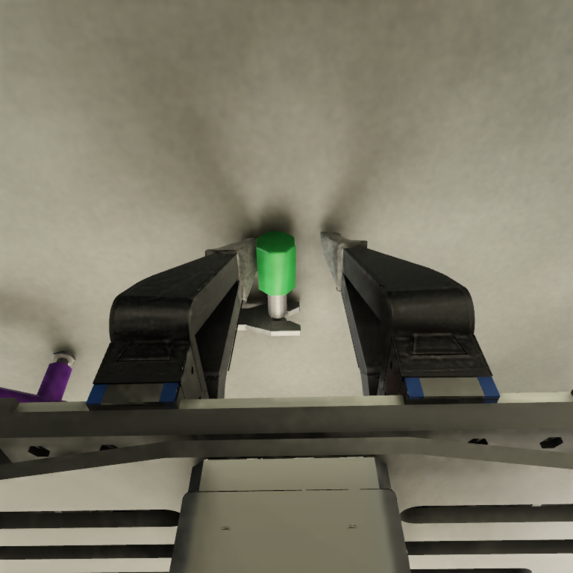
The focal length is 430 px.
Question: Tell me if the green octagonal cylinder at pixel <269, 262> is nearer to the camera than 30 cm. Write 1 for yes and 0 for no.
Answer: 1

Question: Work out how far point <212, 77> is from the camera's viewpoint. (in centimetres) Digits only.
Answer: 13.0

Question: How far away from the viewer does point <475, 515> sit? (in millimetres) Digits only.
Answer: 77

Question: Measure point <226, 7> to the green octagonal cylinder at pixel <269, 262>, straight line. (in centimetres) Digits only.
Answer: 8.0

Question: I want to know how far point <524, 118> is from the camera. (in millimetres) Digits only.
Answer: 147

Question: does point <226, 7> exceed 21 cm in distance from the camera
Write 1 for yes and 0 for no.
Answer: 0

